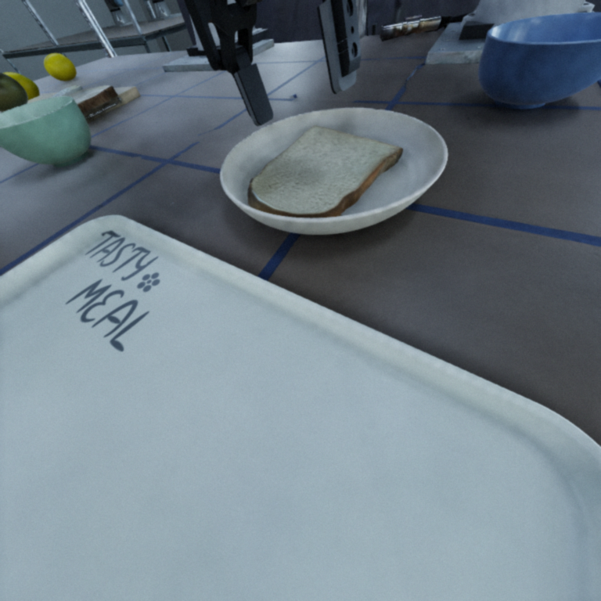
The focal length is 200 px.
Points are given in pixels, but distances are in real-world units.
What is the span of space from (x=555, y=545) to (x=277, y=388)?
0.116 metres

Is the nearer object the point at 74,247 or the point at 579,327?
the point at 579,327

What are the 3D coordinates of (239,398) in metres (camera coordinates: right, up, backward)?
(-0.033, -0.053, -0.109)

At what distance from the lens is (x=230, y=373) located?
11.6 cm

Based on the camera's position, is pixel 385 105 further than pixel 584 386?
Yes

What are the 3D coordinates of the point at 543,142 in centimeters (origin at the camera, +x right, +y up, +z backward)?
(24.9, 16.2, -20.8)

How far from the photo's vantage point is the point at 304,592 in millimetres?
73

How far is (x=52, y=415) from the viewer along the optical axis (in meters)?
0.115

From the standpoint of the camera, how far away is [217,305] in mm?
142

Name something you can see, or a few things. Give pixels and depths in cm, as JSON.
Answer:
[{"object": "yellow lemon", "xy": [67, 73], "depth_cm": 71.2}, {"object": "bread slice", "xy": [314, 185], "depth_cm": 18.0}, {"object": "light green bowl", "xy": [25, 130], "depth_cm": 25.7}, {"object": "blue bowl", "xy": [525, 70], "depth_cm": 20.9}]

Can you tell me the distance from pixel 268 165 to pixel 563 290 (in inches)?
9.66

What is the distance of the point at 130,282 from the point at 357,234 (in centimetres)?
18.8

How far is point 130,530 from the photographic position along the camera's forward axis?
86mm

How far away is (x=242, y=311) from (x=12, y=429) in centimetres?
14.0

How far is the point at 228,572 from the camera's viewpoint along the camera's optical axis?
77mm

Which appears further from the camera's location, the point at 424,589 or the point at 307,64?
the point at 307,64

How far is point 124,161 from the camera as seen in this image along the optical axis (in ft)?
0.985

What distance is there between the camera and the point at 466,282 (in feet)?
0.441
